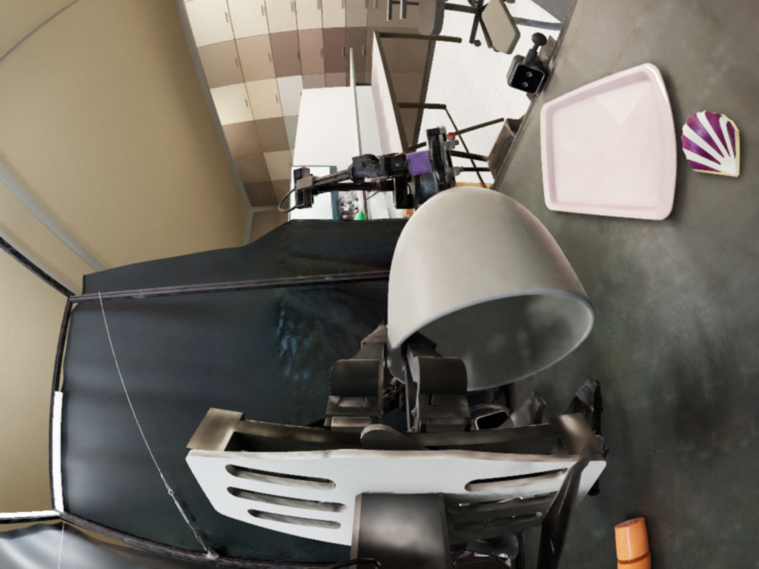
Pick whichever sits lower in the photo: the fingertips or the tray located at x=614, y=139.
the fingertips
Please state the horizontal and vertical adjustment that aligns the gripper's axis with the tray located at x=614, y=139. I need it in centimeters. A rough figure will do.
right 24, up 15
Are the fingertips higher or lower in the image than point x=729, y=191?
lower
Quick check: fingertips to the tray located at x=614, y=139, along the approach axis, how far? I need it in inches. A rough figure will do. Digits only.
5
